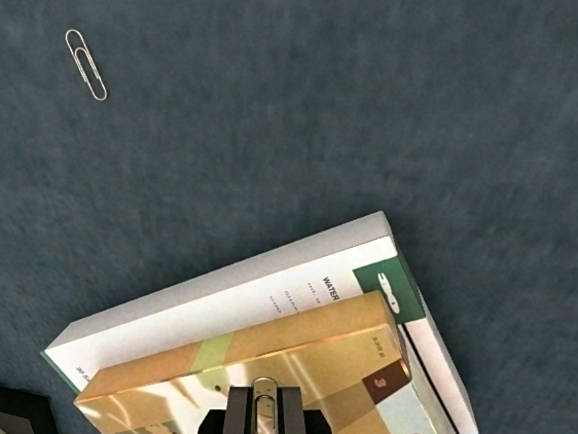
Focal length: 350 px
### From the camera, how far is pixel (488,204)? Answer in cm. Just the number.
14.2

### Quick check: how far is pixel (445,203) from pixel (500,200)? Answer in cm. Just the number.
1.9

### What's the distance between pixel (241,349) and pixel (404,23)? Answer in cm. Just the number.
13.6

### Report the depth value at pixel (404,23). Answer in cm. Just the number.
11.7

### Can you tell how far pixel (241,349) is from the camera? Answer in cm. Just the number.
14.6

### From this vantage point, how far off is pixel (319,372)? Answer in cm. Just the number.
13.6

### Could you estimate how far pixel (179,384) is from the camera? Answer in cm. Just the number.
15.1

